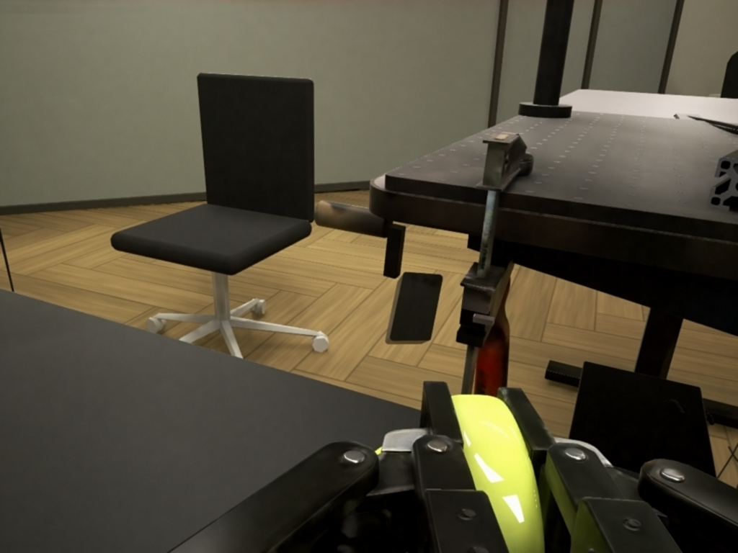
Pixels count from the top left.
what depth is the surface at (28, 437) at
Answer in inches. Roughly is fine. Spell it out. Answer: Thirteen inches
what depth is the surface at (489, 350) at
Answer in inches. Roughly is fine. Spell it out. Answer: Eighteen inches
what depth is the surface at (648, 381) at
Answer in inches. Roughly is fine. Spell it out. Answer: Forty-three inches
